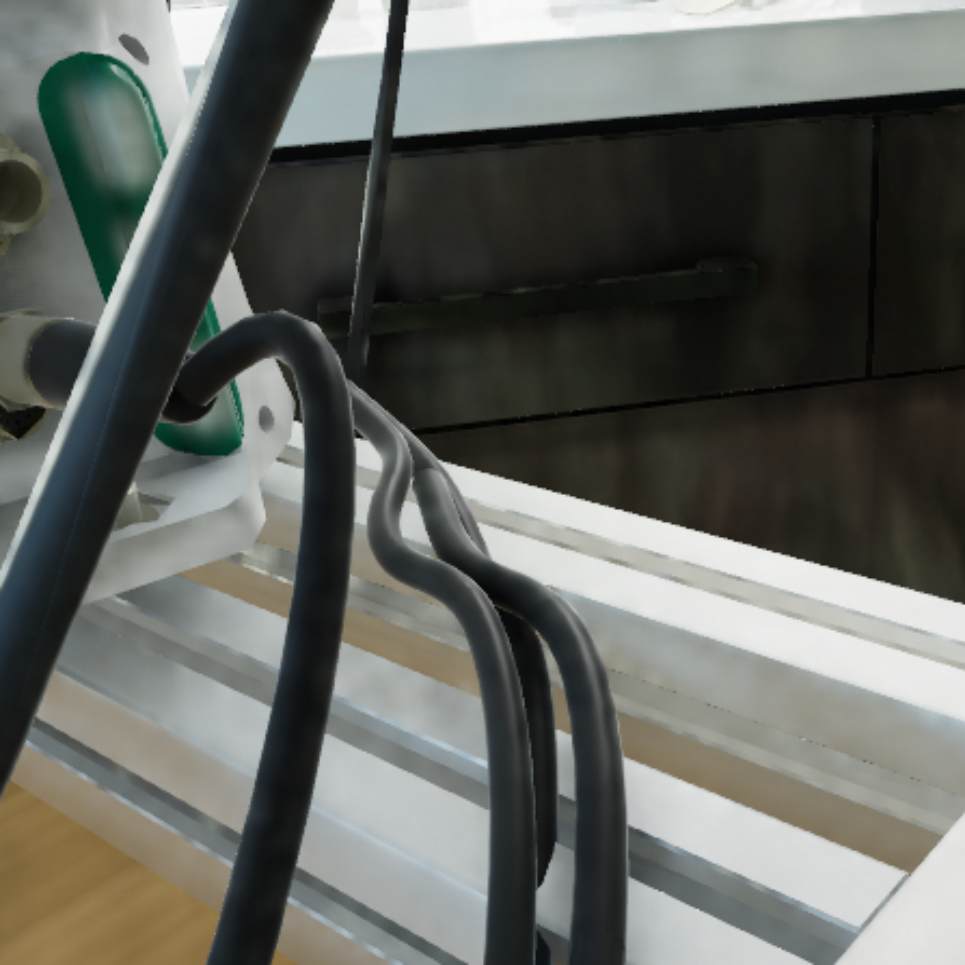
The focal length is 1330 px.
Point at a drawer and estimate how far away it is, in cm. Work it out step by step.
Pixel: (484, 337)
Edge pixels: (607, 134), (630, 403)
Size in pixels = sqrt((630 - 607)^2 + (403 - 134)^2) = 270 px
Physical size: about 14.0 cm
Depth = focal length * physical size / size in pixels = 1330 * 14.0 / 270 = 69.0 cm
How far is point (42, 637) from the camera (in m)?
0.076
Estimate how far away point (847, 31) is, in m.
0.657
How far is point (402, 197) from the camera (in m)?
0.647
